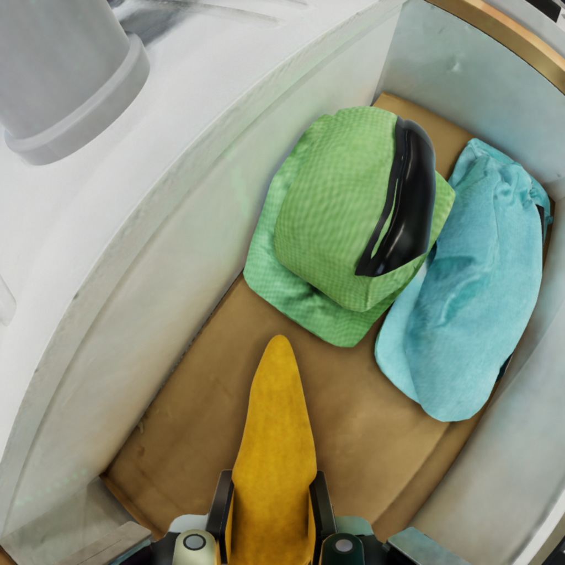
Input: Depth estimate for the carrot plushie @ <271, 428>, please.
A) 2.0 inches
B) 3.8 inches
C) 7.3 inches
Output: B
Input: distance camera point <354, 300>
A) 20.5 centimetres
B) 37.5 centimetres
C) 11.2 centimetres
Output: C
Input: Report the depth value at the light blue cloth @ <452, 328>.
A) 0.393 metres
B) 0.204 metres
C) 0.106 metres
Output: C
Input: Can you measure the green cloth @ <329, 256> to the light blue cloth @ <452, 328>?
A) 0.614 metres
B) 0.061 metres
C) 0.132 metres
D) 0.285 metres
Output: B
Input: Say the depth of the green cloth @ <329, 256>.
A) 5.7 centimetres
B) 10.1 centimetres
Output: B
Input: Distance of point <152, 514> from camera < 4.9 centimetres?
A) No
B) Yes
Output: A
